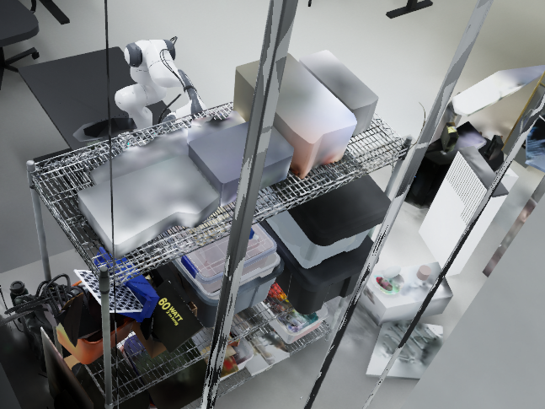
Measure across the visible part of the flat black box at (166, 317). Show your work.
Real size ~ 16.7 cm
Opposite edges: (151, 329), (186, 303)
Size in the image = sqrt((186 - 151)**2 + (329 - 303)**2) = 44 px
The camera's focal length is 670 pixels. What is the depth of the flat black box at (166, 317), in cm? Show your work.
Distance = focal length * real size / size in the image = 670 * 16.7 / 44 = 254.3 cm
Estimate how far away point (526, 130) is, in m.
1.703
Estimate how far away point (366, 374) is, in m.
3.777
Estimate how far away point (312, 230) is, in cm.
269.9
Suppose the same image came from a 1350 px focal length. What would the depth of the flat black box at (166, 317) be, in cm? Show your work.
Distance = focal length * real size / size in the image = 1350 * 16.7 / 44 = 512.4 cm
